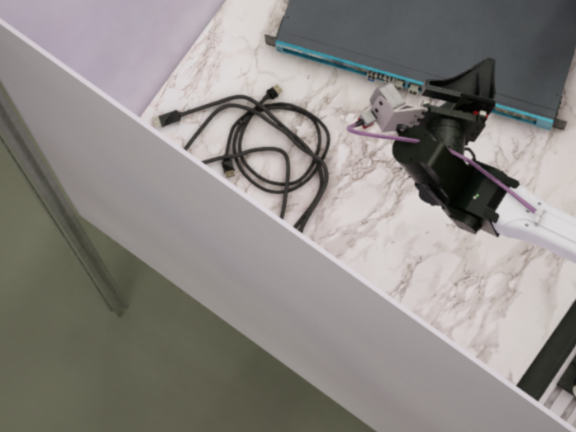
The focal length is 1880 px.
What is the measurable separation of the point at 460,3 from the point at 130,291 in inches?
40.89

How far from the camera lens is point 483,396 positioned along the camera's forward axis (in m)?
1.999

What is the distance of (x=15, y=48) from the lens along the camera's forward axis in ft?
6.699

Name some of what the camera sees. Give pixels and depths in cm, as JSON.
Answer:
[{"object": "long tangled black cable", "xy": [160, 120], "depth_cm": 289.5}]

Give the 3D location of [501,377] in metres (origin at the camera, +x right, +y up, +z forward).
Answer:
(0.211, -0.160, 1.864)

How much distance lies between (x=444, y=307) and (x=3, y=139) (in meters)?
0.742

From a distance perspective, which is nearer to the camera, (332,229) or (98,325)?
(332,229)

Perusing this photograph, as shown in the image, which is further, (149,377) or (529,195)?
(149,377)

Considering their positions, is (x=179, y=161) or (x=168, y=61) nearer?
(x=179, y=161)

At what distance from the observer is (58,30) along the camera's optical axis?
7.760 ft

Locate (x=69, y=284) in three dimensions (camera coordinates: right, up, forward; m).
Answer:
(-0.420, -0.132, 3.629)

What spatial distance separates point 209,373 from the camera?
11.734 feet

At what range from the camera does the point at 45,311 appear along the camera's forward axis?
3.618 meters

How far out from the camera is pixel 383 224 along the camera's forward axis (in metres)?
2.854

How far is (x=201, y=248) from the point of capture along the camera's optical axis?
2.409 m

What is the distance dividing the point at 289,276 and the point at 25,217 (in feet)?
5.258

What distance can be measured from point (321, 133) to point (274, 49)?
155 mm

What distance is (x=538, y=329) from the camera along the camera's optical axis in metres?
2.805
